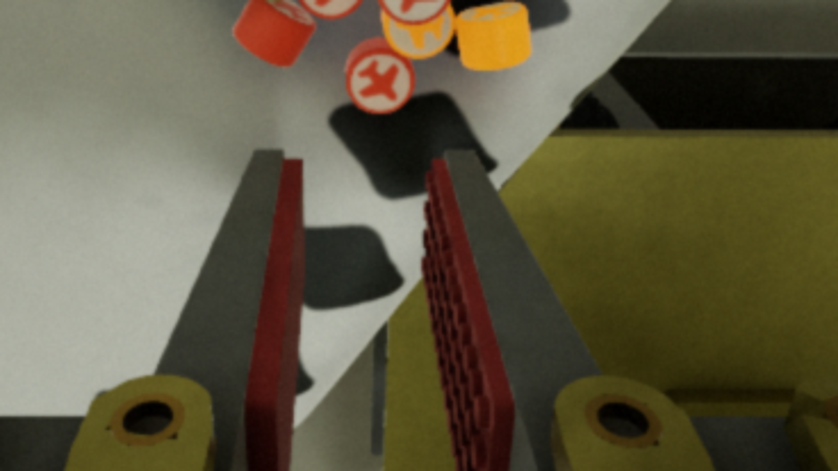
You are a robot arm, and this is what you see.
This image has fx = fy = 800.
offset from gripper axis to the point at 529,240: Right by 0.098m and down by 0.158m
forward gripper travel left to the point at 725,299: 0.264m
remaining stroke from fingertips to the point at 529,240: 0.263m
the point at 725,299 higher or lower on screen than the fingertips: Lower
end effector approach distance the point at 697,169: 0.264m
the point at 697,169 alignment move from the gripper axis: Right by 0.182m and down by 0.116m
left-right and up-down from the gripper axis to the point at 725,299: Right by 0.211m and down by 0.197m
